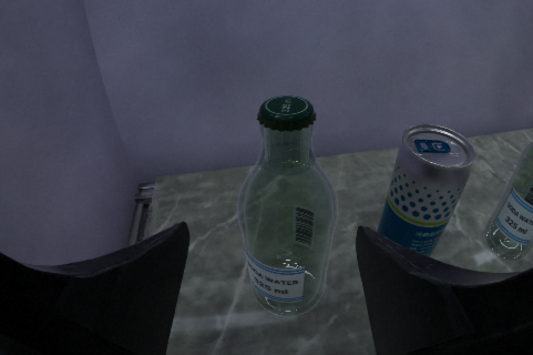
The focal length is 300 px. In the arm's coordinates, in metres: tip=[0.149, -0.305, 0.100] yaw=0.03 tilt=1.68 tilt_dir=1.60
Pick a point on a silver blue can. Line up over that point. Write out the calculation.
Silver blue can: pixel (429, 148)
Going straight down, the gripper lands at: (277, 328)
Gap right in the image: about 0.101 m
Gap up in the image: about 0.055 m
Image right, in the arm's axes = (cos(yaw), sin(yaw)) = (cos(0.03), sin(0.03)) = (1.000, 0.030)
Image up, in the arm's axes = (-sin(yaw), cos(yaw)) = (-0.030, 1.000)
Move = gap right * image right + gap up * image up = 0.101 * (1.000, 0.030) + 0.055 * (-0.030, 1.000) = (0.099, 0.058) m
New position = tip + move = (0.149, -0.305) + (0.099, 0.058) = (0.248, -0.247) m
Distance to move = sqrt(0.099^2 + 0.058^2) = 0.115 m
Lined up to begin with (within 0.02 m)? 0.115 >= 0.02, so no
